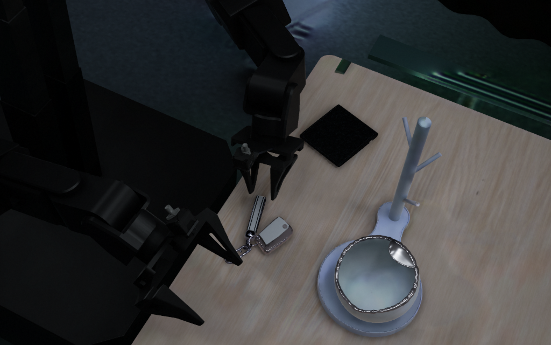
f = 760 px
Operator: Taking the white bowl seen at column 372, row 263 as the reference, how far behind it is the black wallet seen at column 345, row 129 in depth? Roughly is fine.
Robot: 0.2 m
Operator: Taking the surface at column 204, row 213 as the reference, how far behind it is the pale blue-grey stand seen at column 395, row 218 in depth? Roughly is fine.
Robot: 0.3 m
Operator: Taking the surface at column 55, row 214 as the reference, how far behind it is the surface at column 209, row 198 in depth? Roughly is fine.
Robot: 0.7 m
